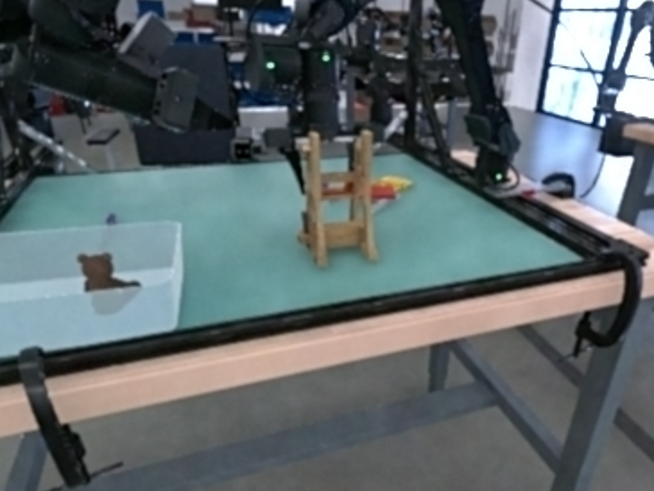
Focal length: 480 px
The depth of the spot at column 257, row 51 is 685 mm.
The scene depth at the spot at column 380, row 172 is 1148 mm.
Measured from the camera, the spot at column 63, row 470 is 465 mm away.
distance from the spot at column 257, row 51 to the spot at column 499, row 484 is roughly 1261 mm
Along the camera's viewing axis, the spot at column 163, row 479 is 1030 mm out.
Of the spot at column 499, row 484 and the spot at column 181, row 49, nearest the camera position is the spot at column 499, row 484.
In this image, the depth of the spot at column 24, row 212 is roughly 934 mm.
